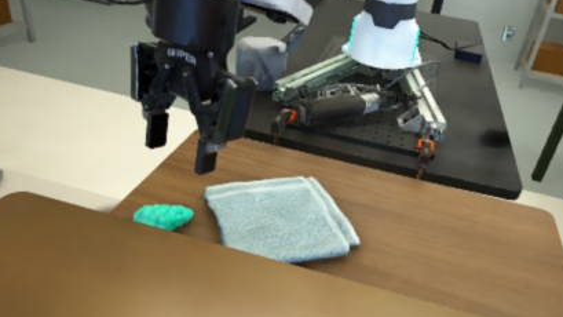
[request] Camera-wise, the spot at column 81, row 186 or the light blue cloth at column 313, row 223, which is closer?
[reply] the light blue cloth at column 313, row 223
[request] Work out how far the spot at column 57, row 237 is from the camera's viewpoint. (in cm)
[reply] ~43.1 centimetres
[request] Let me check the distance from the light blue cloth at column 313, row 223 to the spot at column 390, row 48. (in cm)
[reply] ~51.6 centimetres
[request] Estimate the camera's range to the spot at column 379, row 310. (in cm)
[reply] ~38.6 centimetres
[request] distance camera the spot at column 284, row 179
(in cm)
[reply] ~73.5 centimetres
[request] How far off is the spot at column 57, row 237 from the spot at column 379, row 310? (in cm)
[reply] ~28.6 centimetres
